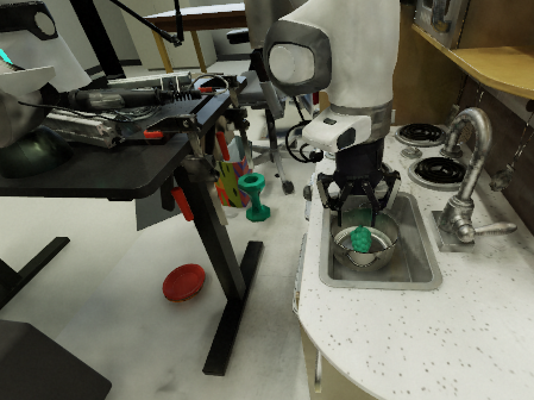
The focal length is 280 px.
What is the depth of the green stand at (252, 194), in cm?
139.4
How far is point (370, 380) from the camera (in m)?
0.329
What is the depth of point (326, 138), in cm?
36.4
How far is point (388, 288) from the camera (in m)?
0.418
